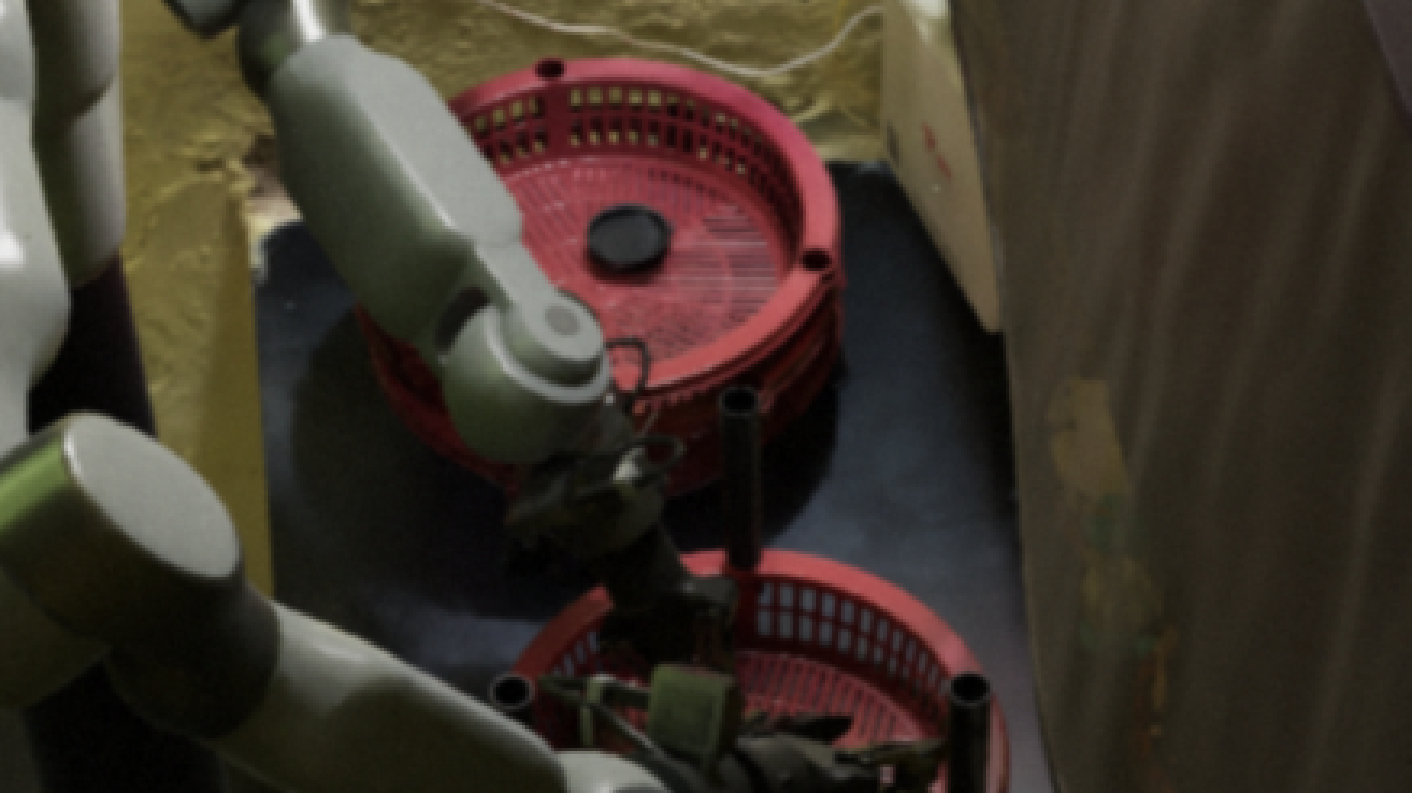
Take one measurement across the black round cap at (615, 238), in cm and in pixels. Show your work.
Physical size ~ 5.4 cm
Endpoints: (586, 238), (669, 238)
Size in the image = 669 - 586 = 83 px
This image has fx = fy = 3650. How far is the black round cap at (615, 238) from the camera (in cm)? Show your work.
Distance = focal length * physical size / size in the image = 3650 * 5.4 / 83 = 237.5 cm
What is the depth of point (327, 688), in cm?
158.2
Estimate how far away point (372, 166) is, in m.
2.142
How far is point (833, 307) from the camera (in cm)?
232.9
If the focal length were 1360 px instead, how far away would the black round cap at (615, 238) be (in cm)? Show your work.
Distance = focal length * physical size / size in the image = 1360 * 5.4 / 83 = 88.5 cm
